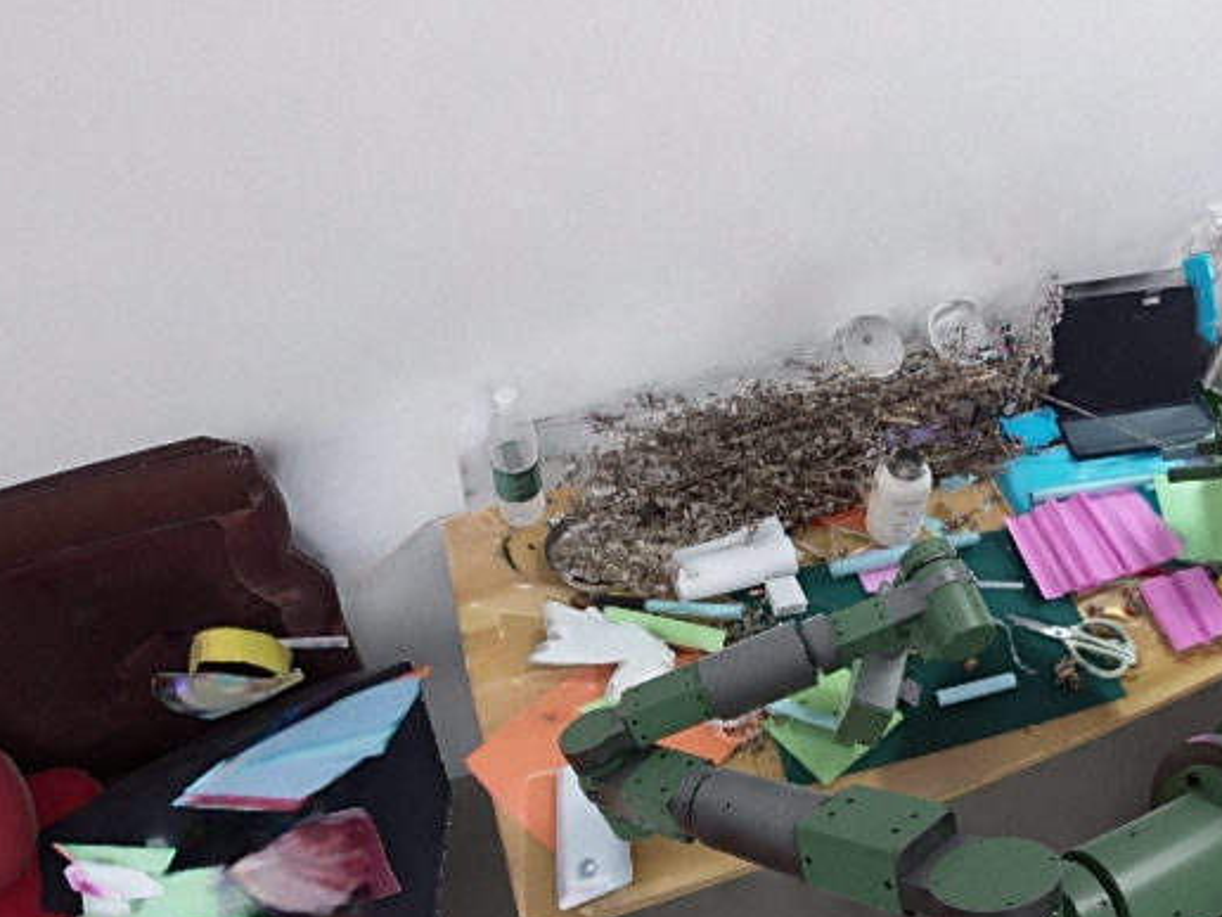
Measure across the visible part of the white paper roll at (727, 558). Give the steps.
Physical span ≈ 15.8 cm
Edge pixels: (670, 573), (790, 543)
Apparent span = √((790 - 670)² + (573 - 543)²) = 124 px
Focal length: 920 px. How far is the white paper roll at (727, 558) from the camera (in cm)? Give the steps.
Depth = focal length · physical span / apparent span = 920 · 15.8 / 124 = 117.2 cm
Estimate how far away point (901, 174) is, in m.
1.089
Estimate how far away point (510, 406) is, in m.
1.065
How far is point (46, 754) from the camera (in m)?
1.203
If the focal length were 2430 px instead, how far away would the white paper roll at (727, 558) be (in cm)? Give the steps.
Depth = focal length · physical span / apparent span = 2430 · 15.8 / 124 = 309.6 cm
